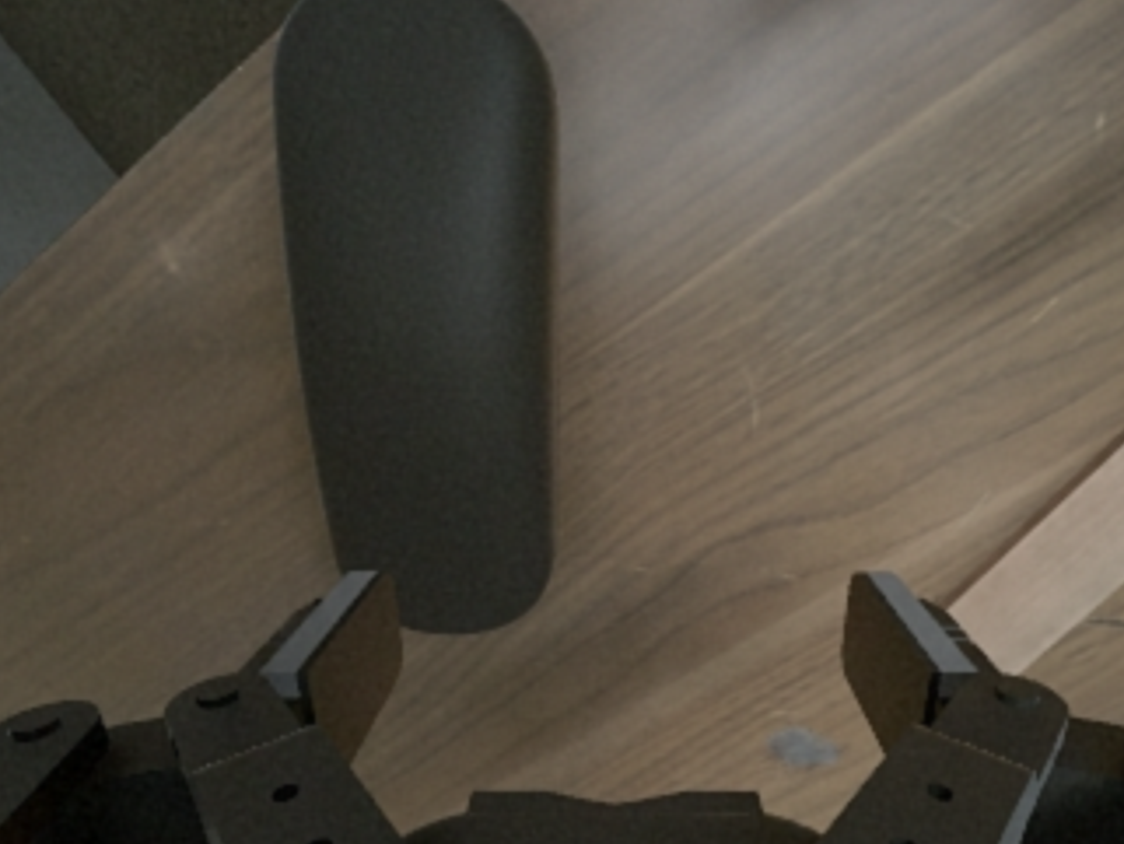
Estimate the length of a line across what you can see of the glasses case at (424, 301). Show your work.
Actual size ≈ 6.3 cm
Edge pixels: (287, 301), (559, 301)
Apparent size = 559 - 287 = 272 px
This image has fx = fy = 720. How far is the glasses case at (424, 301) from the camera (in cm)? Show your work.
Depth = focal length * actual size / apparent size = 720 * 6.3 / 272 = 16.7 cm
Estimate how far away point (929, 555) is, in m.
0.227
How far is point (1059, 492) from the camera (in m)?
0.218
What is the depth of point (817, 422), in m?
0.213
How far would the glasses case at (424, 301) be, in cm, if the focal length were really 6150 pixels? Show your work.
Depth = focal length * actual size / apparent size = 6150 * 6.3 / 272 = 142.4 cm
